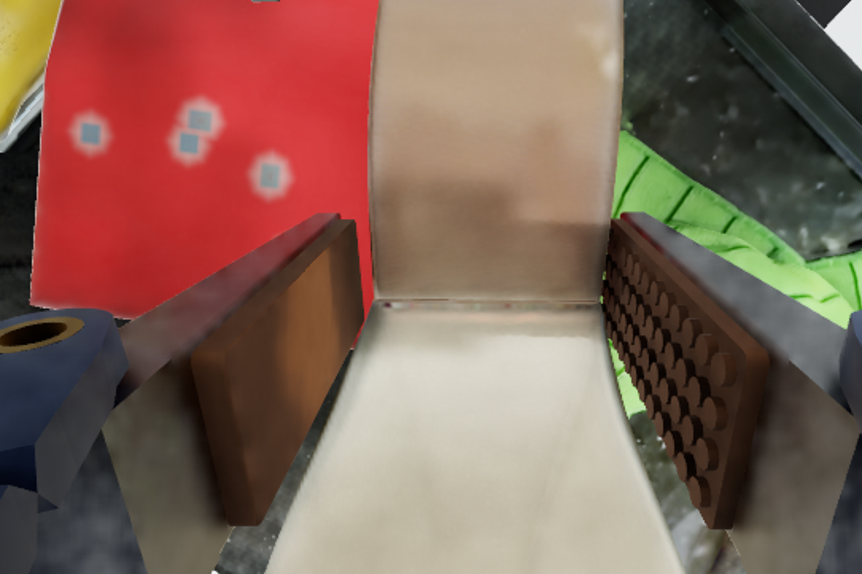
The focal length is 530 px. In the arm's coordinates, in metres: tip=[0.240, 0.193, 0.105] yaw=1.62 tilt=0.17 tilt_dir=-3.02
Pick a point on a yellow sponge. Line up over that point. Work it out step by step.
Yellow sponge: pixel (10, 38)
Where the gripper would land: (484, 228)
Gap right in the image: about -0.235 m
Gap up in the image: about 0.089 m
Image right, in the arm's axes = (cos(yaw), sin(yaw)) = (cos(1.62), sin(1.62)) = (-0.049, 0.999)
Image up, in the arm's axes = (-sin(yaw), cos(yaw)) = (-0.999, -0.049)
Move = gap right * image right + gap up * image up = -0.235 * (-0.049, 0.999) + 0.089 * (-0.999, -0.049) = (-0.077, -0.239) m
Goal = tip + move = (0.240, 0.193) + (-0.077, -0.239) = (0.163, -0.046) m
Length of the move = sqrt((-0.077)^2 + (-0.239)^2) = 0.251 m
Lined up to begin with (within 0.02 m)? 0.251 >= 0.02, so no
